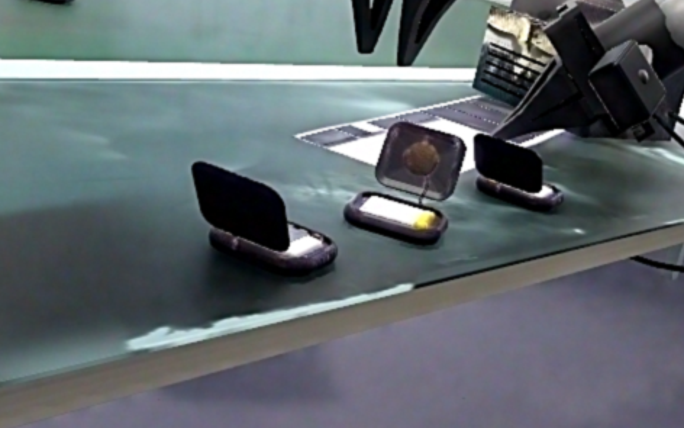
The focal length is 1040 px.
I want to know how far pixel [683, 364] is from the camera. Roughly 2.41 m.
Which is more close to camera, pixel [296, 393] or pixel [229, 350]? Pixel [229, 350].
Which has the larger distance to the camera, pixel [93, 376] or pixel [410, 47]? Pixel [410, 47].
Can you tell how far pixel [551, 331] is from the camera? Roughly 2.44 m.
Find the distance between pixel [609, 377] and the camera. Roughly 2.26 m.
